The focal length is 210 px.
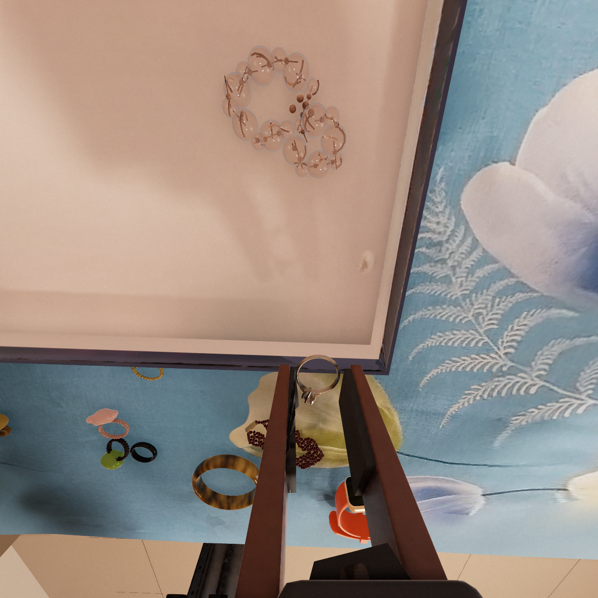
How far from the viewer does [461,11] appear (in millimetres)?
72

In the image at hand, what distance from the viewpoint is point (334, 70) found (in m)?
0.100

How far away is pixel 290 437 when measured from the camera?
0.068 meters

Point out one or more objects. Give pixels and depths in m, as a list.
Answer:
- pink ring (111, 416): 0.163 m
- dark red beaded bracelet (315, 459): 0.183 m
- black beaded ring (111, 460): 0.177 m
- mottled brown bangle (224, 459): 0.179 m
- clear bead bracelet (336, 136): 0.093 m
- silver ring (309, 396): 0.100 m

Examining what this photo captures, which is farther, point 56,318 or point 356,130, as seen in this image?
point 56,318

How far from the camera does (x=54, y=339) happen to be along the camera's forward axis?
142 millimetres

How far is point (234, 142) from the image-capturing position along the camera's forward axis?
0.110 meters

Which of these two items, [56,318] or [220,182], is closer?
[220,182]

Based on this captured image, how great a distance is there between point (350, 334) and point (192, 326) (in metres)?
0.108

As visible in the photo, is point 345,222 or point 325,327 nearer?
point 345,222

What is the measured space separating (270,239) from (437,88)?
3.76 inches

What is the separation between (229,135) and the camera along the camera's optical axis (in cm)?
10.9

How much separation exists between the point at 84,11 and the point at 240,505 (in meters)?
0.336

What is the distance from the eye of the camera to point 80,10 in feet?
0.312

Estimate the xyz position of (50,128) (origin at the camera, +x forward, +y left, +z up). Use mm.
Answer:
(110, 128, 88)

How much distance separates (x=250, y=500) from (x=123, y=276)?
21.6 cm

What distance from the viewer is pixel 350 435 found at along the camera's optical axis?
0.081 m

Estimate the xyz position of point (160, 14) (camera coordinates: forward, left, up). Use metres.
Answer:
(0.095, 0.062, 0.127)
